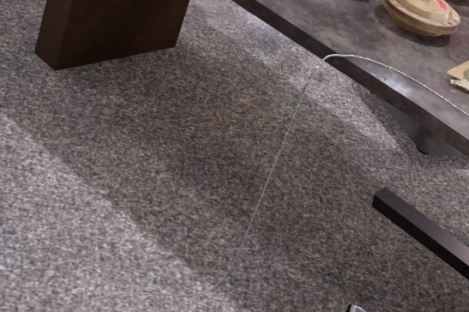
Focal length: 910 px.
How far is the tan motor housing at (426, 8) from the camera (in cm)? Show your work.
True size ≈ 15.1 cm
Endpoints: (390, 15), (449, 5)
Size in the image = √((449 − 390)² + (15 − 5)²) = 60 px
Depth = focal length × true size / size in the image = 910 × 15.1 / 60 = 229.0 cm
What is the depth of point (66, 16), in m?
2.666
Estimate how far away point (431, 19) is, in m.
2.138
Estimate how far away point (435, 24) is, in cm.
212.6
